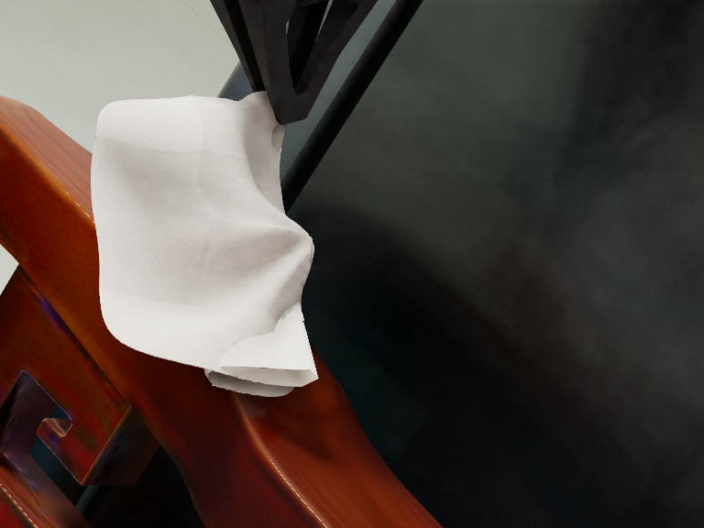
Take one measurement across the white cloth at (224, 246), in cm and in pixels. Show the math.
Real size ≈ 9.0 cm
Opposite edges: (99, 255), (312, 240)
Apparent size = sqrt((312 - 99)^2 + (255 - 240)^2) = 214 px
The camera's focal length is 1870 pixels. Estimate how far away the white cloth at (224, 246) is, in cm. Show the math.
Depth = focal length * real size / apparent size = 1870 * 9.0 / 214 = 78.6 cm
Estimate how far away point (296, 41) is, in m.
0.804
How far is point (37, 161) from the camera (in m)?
0.805
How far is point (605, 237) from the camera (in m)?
0.836
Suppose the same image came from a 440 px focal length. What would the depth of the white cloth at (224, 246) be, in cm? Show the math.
Depth = focal length * real size / apparent size = 440 * 9.0 / 214 = 18.5 cm
